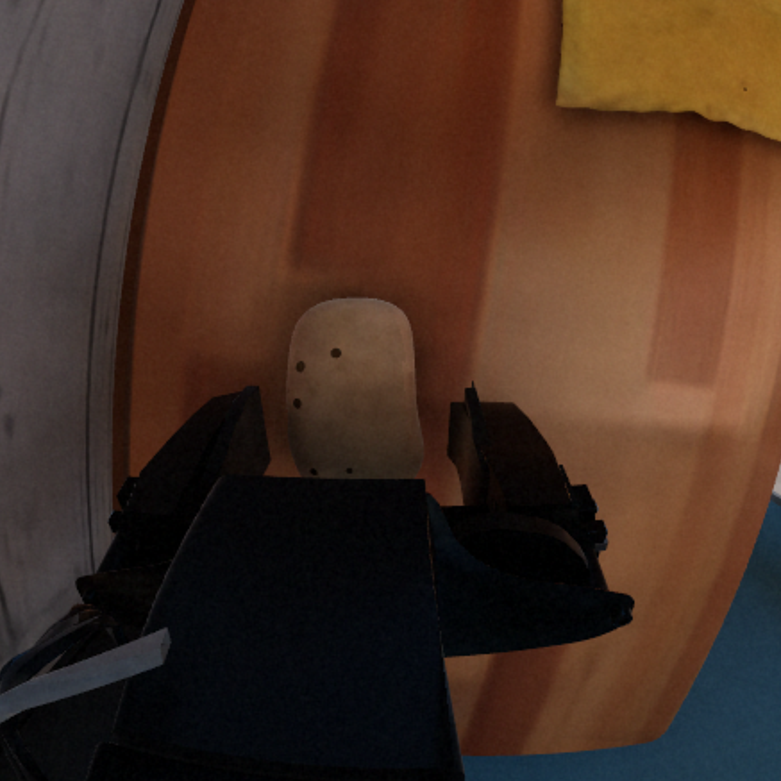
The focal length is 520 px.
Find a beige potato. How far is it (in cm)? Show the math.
Location: (340, 408)
Endpoints: (285, 388), (416, 388)
Size in the image = 416 - 285 = 131 px
Physical size: about 3.4 cm
Distance = focal length * physical size / size in the image = 520 * 3.4 / 131 = 13.5 cm
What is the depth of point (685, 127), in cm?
15.4
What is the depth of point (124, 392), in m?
0.16
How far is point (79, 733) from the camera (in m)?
0.09
